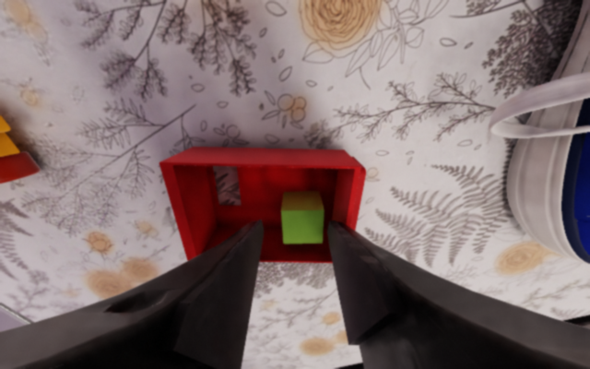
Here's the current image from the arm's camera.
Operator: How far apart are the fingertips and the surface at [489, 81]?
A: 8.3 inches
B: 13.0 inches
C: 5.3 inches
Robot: C
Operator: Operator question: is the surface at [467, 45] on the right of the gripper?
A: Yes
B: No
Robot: A
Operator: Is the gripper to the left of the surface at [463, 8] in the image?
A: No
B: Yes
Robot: B
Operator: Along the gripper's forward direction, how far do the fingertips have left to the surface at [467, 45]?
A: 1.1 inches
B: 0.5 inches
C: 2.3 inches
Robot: C
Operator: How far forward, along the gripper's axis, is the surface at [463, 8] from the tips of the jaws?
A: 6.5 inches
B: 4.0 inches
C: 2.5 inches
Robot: C
